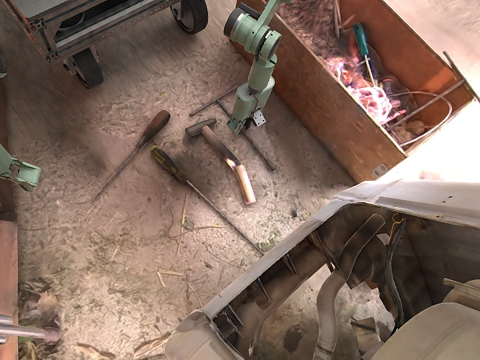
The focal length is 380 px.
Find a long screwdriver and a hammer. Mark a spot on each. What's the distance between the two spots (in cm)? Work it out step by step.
Long screwdriver: at (165, 158), depth ≈ 100.3 cm
Hammer: at (244, 183), depth ≈ 100.2 cm
Difference across the image ≈ 22.0 cm
Depth difference = 100.3 - 100.2 = 0.1 cm
Total distance = √(difference across the image² + depth difference²) = √(22.0² + 0.1²) = 22.0 cm
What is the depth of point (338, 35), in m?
1.094
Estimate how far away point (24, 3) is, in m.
0.694
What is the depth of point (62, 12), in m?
0.721
